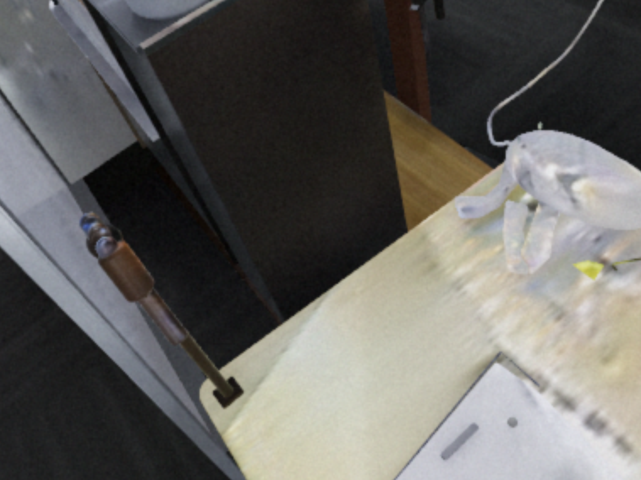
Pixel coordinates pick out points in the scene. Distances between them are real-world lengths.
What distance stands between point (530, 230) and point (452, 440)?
1.145ft

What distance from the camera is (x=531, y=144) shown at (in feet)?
3.52

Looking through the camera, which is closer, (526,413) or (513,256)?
(526,413)

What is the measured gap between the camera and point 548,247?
3.373 ft

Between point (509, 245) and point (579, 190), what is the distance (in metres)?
0.14

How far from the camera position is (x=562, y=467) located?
0.88 metres

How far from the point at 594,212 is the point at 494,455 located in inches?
15.58

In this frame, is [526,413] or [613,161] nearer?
[526,413]

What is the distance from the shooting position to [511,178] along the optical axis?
110.9cm

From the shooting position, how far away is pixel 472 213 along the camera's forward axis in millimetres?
1098

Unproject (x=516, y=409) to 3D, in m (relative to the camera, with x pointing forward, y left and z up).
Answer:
(0.926, -0.265, -0.229)

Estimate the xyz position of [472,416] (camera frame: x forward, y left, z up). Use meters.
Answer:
(0.932, -0.207, -0.240)

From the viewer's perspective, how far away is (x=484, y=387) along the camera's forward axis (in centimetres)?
95.0

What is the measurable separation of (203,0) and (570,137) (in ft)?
2.16

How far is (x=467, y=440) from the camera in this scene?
0.92 m

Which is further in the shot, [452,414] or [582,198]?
[582,198]

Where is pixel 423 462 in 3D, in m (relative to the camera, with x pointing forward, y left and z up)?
(0.912, -0.137, -0.296)

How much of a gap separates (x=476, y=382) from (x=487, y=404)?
0.04 m

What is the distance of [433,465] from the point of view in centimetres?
90.7

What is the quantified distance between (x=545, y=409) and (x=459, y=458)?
5.30 inches

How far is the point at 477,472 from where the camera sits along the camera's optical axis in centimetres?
89.3
